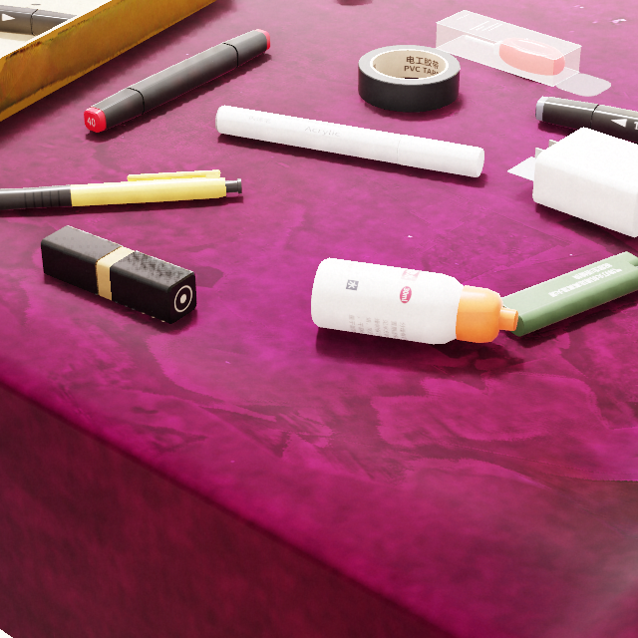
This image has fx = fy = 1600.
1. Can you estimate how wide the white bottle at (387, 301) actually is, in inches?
Around 1.2 inches.
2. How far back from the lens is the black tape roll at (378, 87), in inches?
Around 35.1 inches.
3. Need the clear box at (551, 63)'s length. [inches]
Around 3.6 inches.
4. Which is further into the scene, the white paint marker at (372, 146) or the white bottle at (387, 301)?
The white paint marker.
